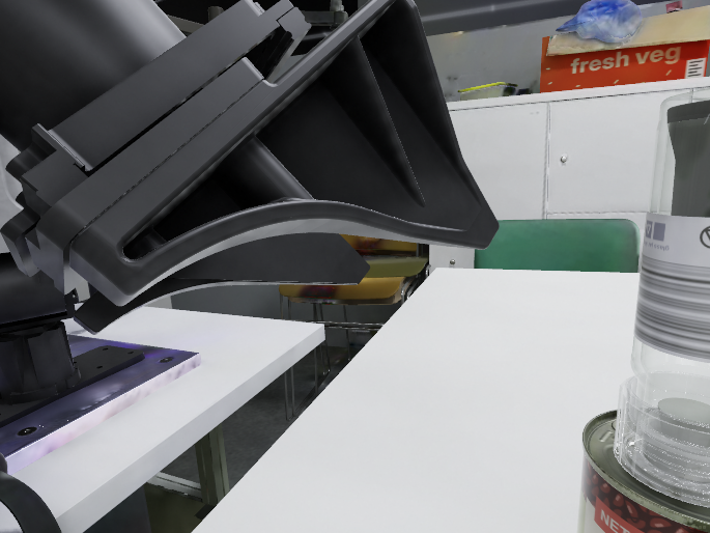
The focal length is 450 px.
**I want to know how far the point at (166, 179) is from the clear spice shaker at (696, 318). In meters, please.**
0.16 m

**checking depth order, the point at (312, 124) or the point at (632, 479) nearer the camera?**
the point at (312, 124)

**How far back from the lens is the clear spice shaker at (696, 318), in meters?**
0.14 m

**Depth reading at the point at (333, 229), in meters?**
0.11 m

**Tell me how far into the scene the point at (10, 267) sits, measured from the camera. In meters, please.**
0.36 m

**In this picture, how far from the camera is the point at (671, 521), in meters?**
0.15 m

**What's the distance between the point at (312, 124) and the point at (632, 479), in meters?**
0.17 m

